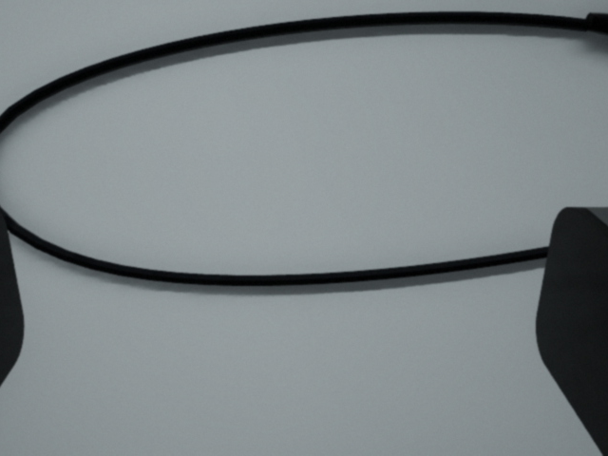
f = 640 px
I'd like the distance from the camera to the spot at (164,50). I need it in mm. Leave out the unit. 176
I'd like the distance from the camera to the spot at (556,21). I need it in mm. Leave out the unit. 179
I'd like the distance from the camera to the spot at (0,285). I need it in mm. Leave out the unit. 79
I'd like the distance from the camera to the spot at (552,259). I need it in mm. Leave out the unit. 83
